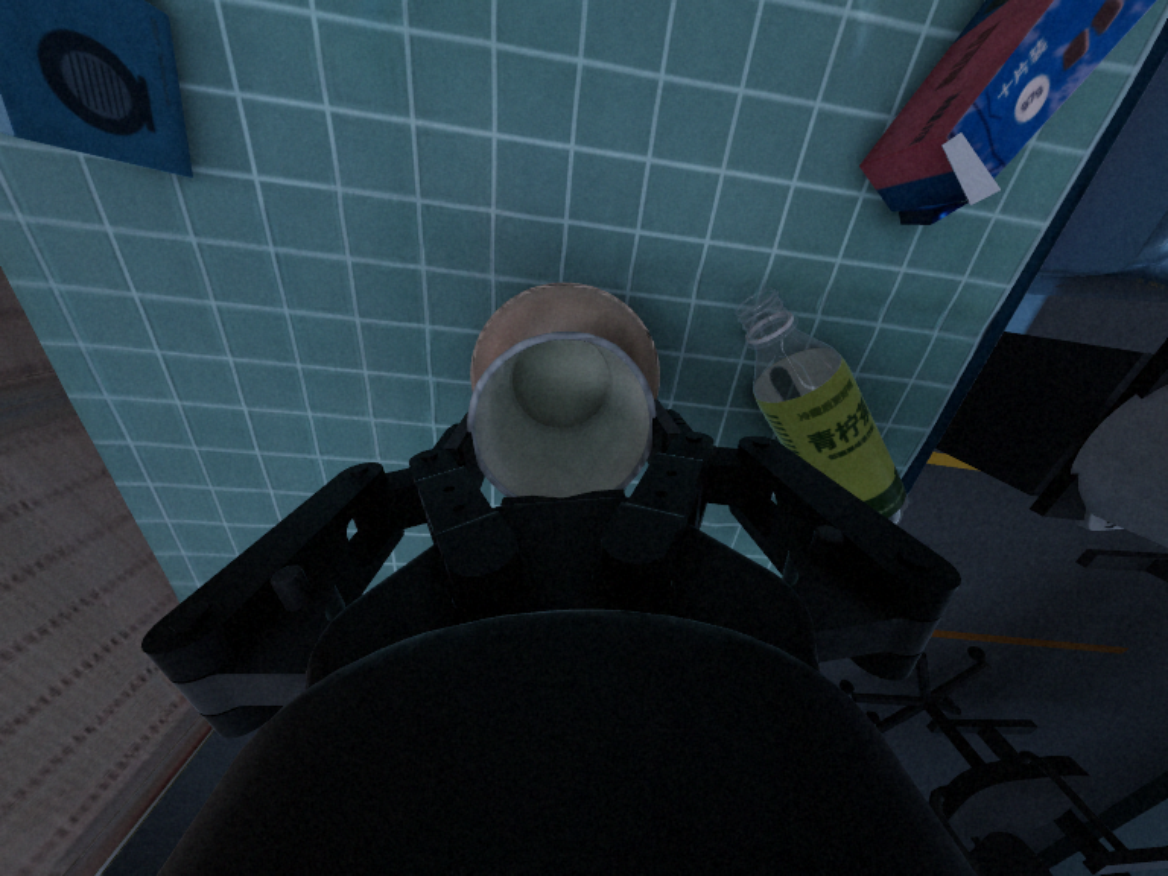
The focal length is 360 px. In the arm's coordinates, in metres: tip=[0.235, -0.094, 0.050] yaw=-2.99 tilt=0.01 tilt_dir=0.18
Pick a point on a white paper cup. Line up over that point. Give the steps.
White paper cup: at (542, 385)
Going straight down, the gripper lands at: (565, 387)
Error right in the picture ≈ -0.013 m
Error up in the picture ≈ 0.002 m
Picture right, in the arm's axes = (cos(yaw), sin(yaw)) = (cos(-2.99), sin(-2.99)) = (-0.989, -0.151)
Picture up, in the arm's axes = (-sin(yaw), cos(yaw)) = (0.151, -0.989)
Move = error right × picture right + error up × picture up = -0.013 × (-0.989, -0.151) + 0.002 × (0.151, -0.989) = (0.013, 0.000) m
New position = tip + move = (0.235, -0.094) + (0.013, 0.000) = (0.248, -0.094) m
Distance to move = √(0.013² + 0.000²) = 0.013 m
Lined up before moving (within 0.02 m)? 0.013 < 0.02, so yes
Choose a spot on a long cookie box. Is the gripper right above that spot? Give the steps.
Long cookie box: at (1063, 37)
Going straight down, the gripper lands at: (565, 387)
Error right in the picture ≈ 0.236 m
Error up in the picture ≈ 0.144 m
Picture right, in the arm's axes = (cos(yaw), sin(yaw)) = (cos(-2.99), sin(-2.99)) = (-0.989, -0.151)
Picture up, in the arm's axes = (-sin(yaw), cos(yaw)) = (0.151, -0.989)
Move = error right × picture right + error up × picture up = 0.236 × (-0.989, -0.151) + 0.144 × (0.151, -0.989) = (-0.212, -0.178) m
New position = tip + move = (0.235, -0.094) + (-0.212, -0.178) = (0.023, -0.272) m
Distance to move = √((-0.212)² + (-0.178)²) = 0.277 m
Lined up (within 0.02 m)? 0.277 ≥ 0.02, so no
